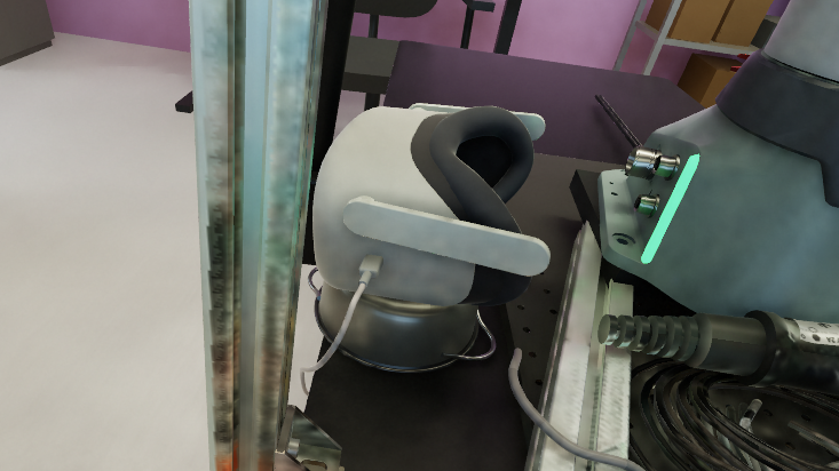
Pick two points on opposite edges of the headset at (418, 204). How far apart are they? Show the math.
Actual size ≈ 10.1 cm
Opposite edges: (313, 204), (505, 204)
Size in the image = 505 - 313 = 192 px
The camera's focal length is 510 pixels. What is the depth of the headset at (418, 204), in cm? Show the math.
Depth = focal length · actual size / size in the image = 510 · 10.1 / 192 = 26.8 cm
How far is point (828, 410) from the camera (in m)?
0.321
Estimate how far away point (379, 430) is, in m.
0.305
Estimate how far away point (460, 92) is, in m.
0.853
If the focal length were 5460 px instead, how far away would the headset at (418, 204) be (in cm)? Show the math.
Depth = focal length · actual size / size in the image = 5460 · 10.1 / 192 = 287.2 cm
